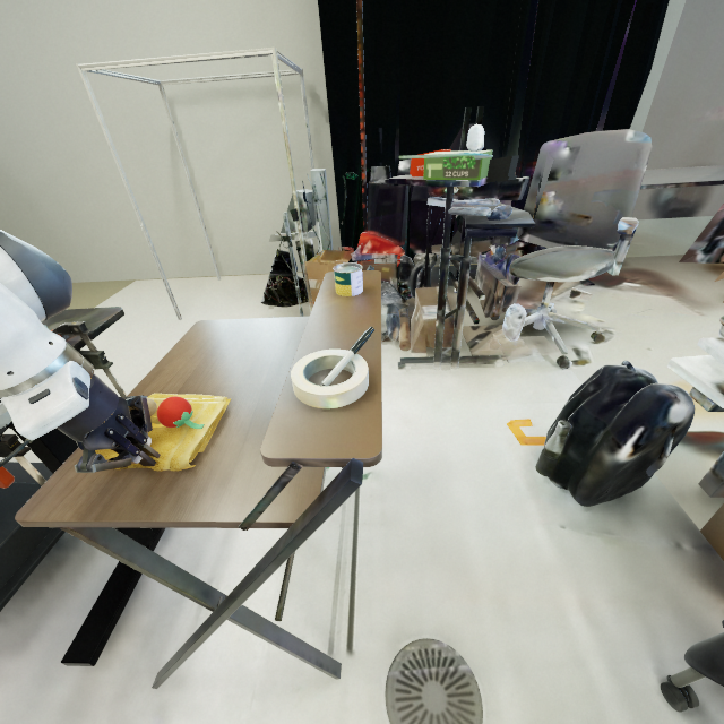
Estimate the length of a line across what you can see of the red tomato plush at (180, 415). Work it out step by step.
Real size: about 5.0 cm
Endpoints: (180, 426), (181, 397)
Apparent size = sqrt((181 - 180)^2 + (426 - 397)^2) = 29 px
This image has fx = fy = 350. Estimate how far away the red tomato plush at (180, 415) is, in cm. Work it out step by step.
Depth = focal length * real size / apparent size = 350 * 5.0 / 29 = 60.3 cm
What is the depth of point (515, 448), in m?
1.444
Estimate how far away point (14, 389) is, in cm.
37.8
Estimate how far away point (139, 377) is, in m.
2.042
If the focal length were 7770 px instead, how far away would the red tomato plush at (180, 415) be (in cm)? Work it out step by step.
Depth = focal length * real size / apparent size = 7770 * 5.0 / 29 = 1339.7 cm
